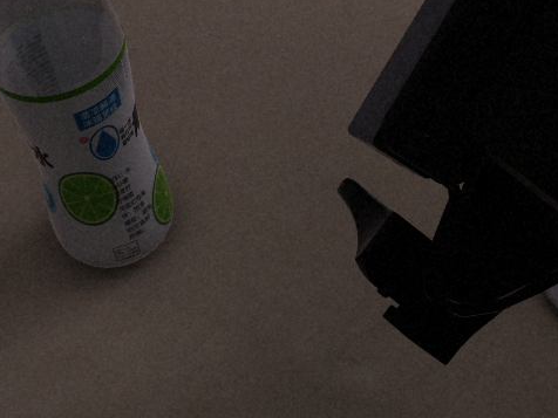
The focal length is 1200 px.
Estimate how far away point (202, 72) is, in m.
0.764
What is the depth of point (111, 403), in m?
0.596
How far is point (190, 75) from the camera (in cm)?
76.3
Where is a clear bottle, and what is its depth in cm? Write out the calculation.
Pixel: (45, 47)
Edges: (14, 120), (132, 77)
Span in pixels = √((132 − 14)² + (120 − 77)²) = 126 px
Physical span ≈ 6.1 cm
Distance = focal length × physical span ÷ span in pixels = 1200 × 6.1 ÷ 126 = 58.1 cm
